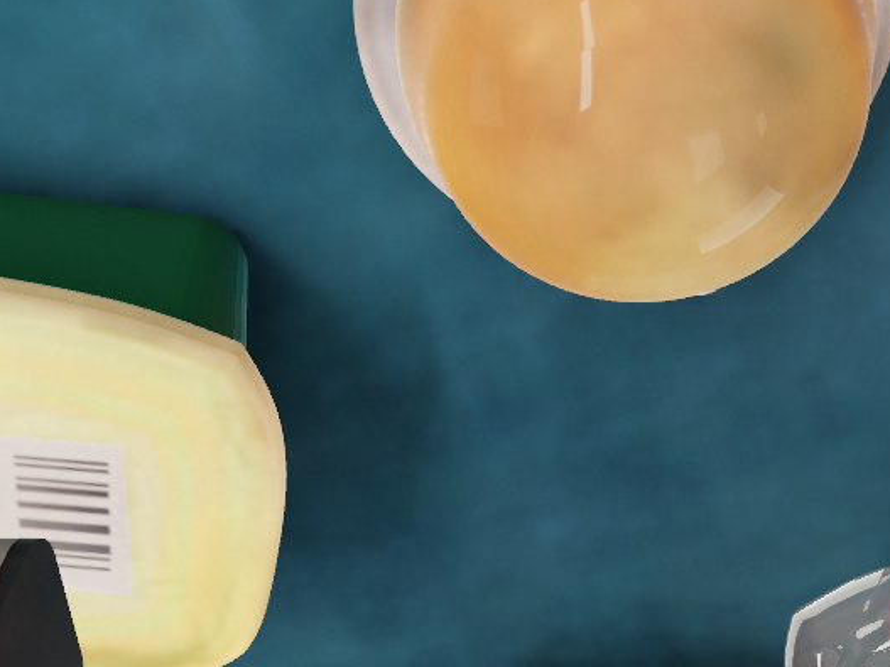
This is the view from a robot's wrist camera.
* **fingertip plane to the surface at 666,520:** 113 mm
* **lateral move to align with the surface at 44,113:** 83 mm left
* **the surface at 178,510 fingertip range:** 97 mm
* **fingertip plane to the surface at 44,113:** 114 mm
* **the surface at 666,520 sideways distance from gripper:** 30 mm right
